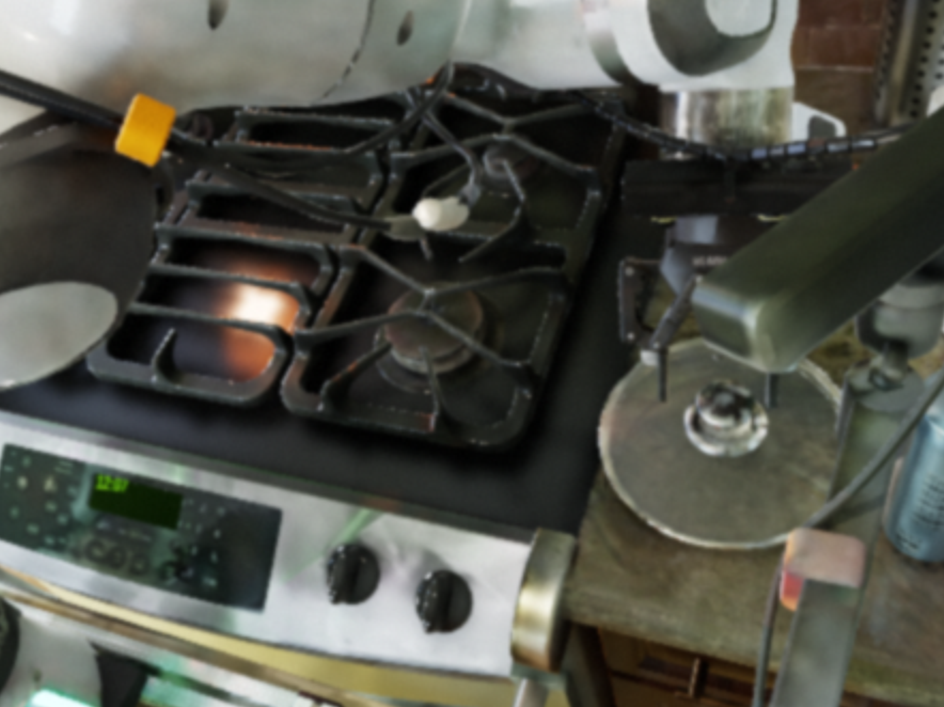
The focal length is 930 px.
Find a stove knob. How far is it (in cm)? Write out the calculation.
Location: (455, 603)
Endpoints: (444, 570), (444, 634)
Apparent size = 634 - 570 = 64 px
Real size ≈ 4.9 cm
Distance from the camera = focal length · real size / apparent size = 930 · 4.9 / 64 = 71.2 cm
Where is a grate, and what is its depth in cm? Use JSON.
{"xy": [306, 404], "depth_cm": 79.6}
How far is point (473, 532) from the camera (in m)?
0.71
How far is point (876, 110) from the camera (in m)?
0.91
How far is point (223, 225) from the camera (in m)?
0.97
